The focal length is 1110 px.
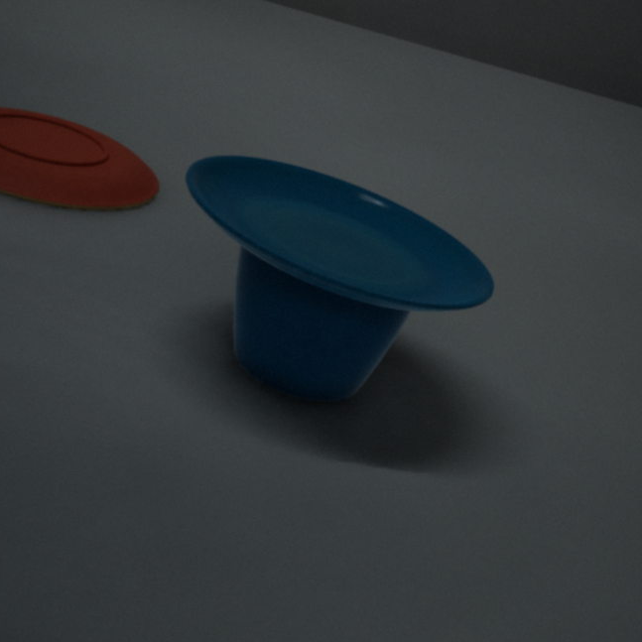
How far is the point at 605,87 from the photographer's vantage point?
1.103m

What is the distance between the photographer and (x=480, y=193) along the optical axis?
621 mm

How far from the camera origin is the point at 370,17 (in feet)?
3.352

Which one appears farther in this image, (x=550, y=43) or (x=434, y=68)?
(x=550, y=43)

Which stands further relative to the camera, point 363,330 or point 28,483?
point 363,330

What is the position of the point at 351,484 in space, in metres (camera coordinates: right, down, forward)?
(0.008, 0.045, 0.302)

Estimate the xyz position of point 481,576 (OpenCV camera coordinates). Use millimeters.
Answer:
(41, 65, 282)

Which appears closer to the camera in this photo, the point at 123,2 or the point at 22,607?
the point at 22,607

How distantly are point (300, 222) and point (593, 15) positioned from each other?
81.5 centimetres

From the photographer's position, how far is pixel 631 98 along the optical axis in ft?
3.657

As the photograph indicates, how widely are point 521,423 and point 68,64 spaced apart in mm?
351

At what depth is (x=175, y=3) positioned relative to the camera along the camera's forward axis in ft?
2.787

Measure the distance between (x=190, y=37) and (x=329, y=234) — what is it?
456 mm

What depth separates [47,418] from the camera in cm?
28.7

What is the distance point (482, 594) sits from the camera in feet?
0.900

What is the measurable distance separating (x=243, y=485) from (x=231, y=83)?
0.432 meters

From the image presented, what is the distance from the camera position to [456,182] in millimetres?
629
